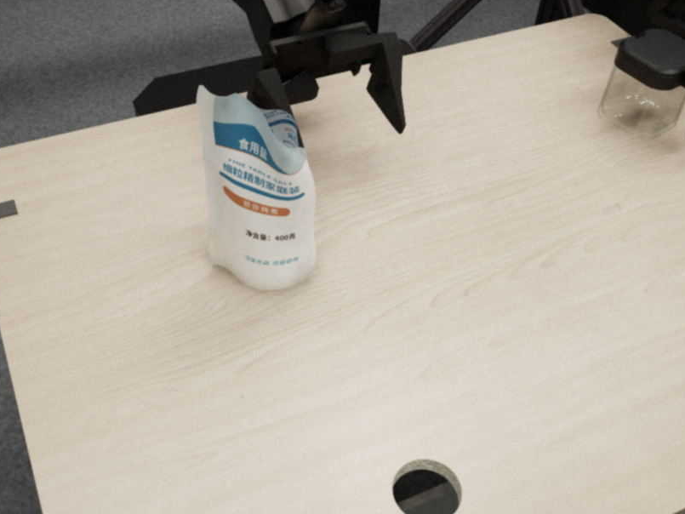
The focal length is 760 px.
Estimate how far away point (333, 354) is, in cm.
62.0
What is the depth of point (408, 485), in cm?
123.4
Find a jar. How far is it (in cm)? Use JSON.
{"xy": [663, 74], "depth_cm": 75.5}
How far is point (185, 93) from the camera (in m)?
1.50
